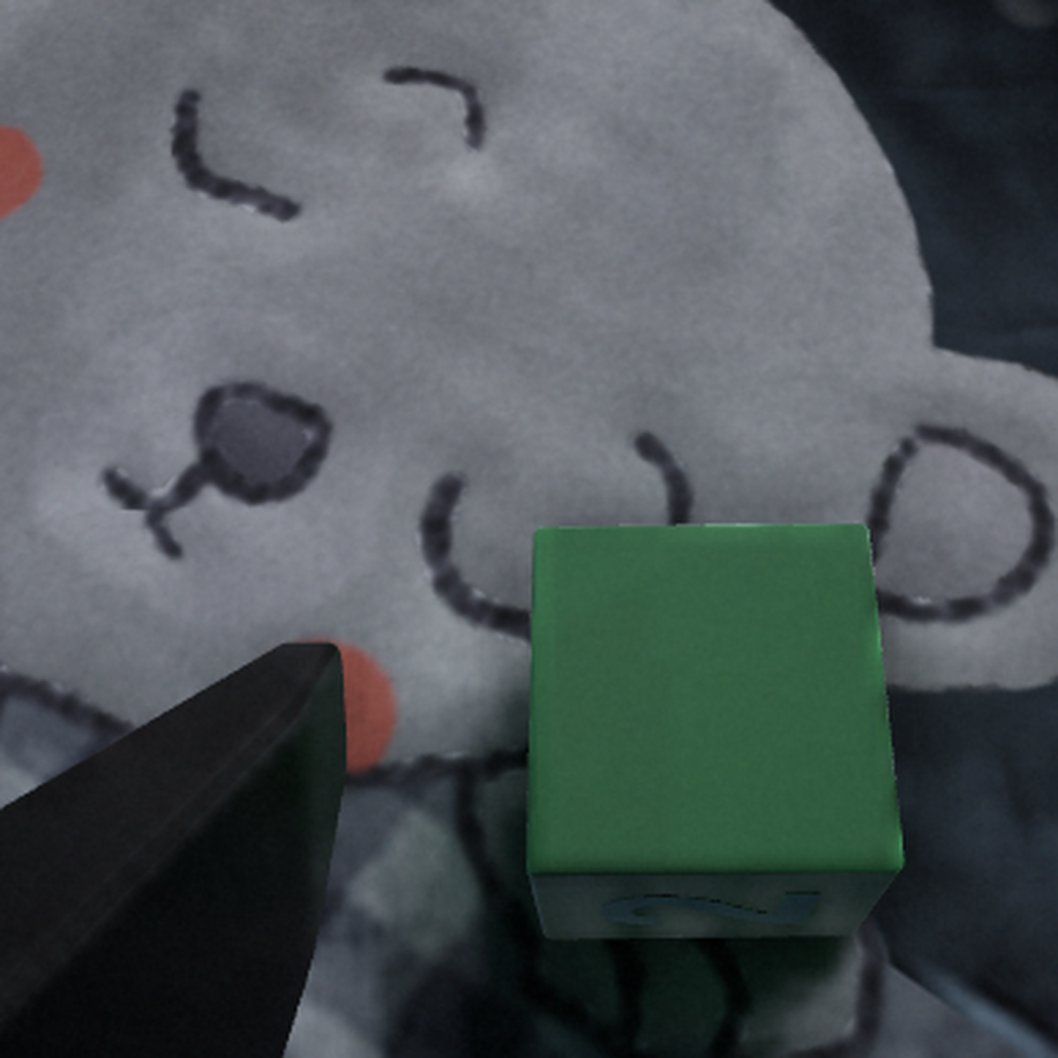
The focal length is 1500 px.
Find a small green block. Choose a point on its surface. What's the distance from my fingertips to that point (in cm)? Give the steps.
Where the fingertips would meet: pixel (726, 710), depth ≈ 11.0 cm
Small green block: pixel (715, 764), depth ≈ 11.8 cm
Ahead = object depth − fingertip depth = 11.8 − 11.0 = 0.8 cm
Right of the fingertips ≈ 0.0 cm
Down from the fingertips ≈ 0.6 cm
Total distance = √(ahead² + right² + down²) = √(0.8² + 0.0² + 0.6²) = 1.0 cm
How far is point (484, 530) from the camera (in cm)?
15.9
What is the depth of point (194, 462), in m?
0.163
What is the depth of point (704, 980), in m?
0.136
